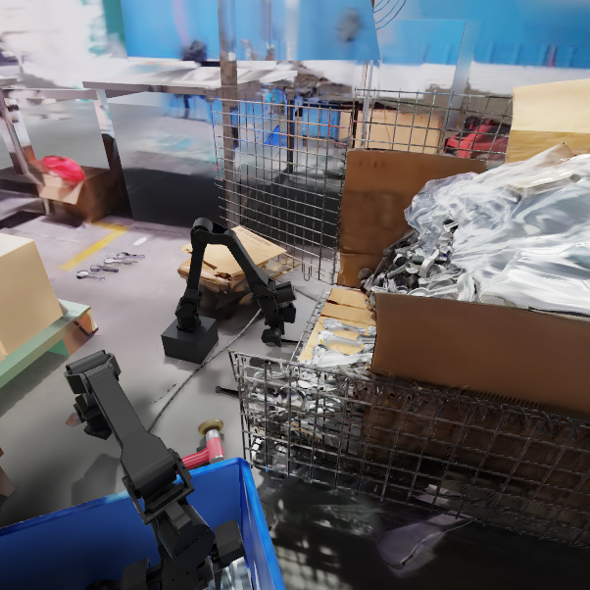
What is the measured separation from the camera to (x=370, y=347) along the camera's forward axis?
2.655 ft

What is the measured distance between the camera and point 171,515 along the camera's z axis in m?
0.531

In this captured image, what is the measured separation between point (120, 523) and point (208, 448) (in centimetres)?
34.7

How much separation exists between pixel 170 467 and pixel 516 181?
2.958 feet

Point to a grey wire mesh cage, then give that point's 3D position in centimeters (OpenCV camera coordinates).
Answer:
(270, 445), at (-6.3, 37.5, 96.7)

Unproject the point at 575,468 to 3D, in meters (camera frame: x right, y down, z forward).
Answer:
(0.473, 0.293, 0.659)

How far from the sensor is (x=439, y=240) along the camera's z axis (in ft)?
3.495

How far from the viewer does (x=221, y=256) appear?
1533 mm

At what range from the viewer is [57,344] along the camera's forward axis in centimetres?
134.1

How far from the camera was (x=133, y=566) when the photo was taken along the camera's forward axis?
0.609 metres

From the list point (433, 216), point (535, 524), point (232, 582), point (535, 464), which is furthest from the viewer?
point (433, 216)

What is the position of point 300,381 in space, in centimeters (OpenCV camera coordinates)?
(1.1, 19.5, 87.0)

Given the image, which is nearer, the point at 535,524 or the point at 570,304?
the point at 570,304

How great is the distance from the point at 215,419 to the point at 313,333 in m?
0.417

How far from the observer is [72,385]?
66.5cm

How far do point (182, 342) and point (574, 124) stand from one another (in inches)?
50.14

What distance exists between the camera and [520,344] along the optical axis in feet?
1.703
